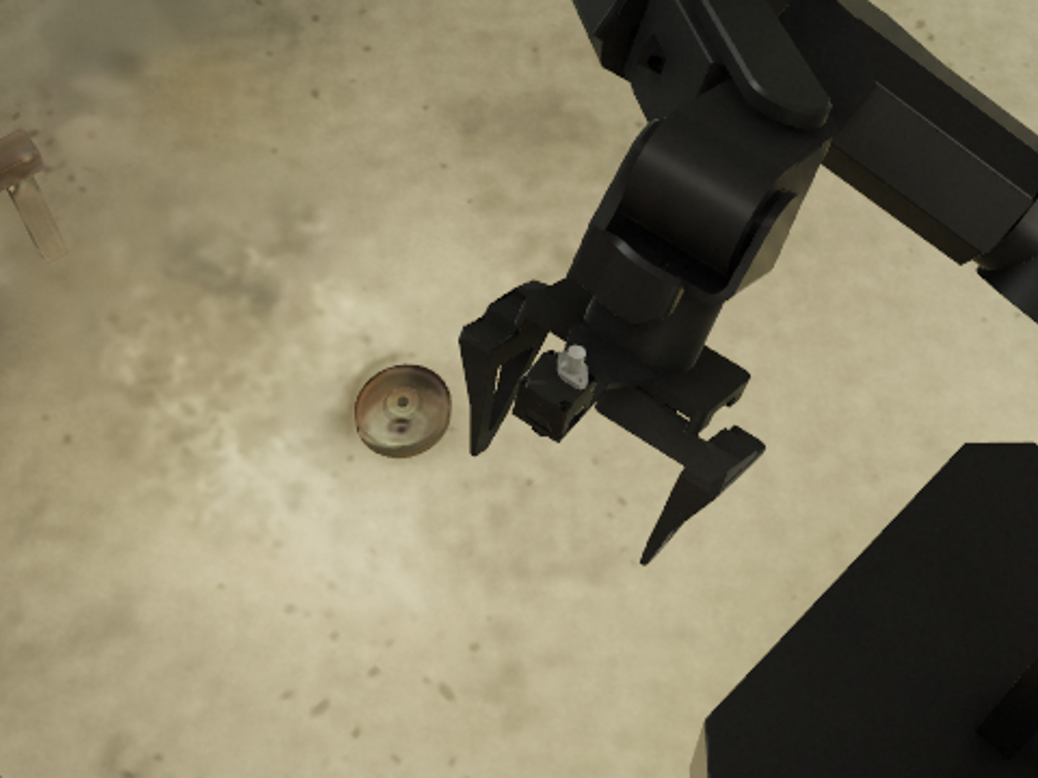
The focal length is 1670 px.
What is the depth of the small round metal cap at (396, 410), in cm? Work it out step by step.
Physical span ≈ 12.9 cm
Endpoints: (354, 410), (451, 410)
Span in the image = 451 - 354 = 97 px
Distance = focal length · physical span / span in the image = 1670 · 12.9 / 97 = 222.1 cm
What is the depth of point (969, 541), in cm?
199.0
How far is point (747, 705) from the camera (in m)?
1.88
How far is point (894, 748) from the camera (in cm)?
186.7
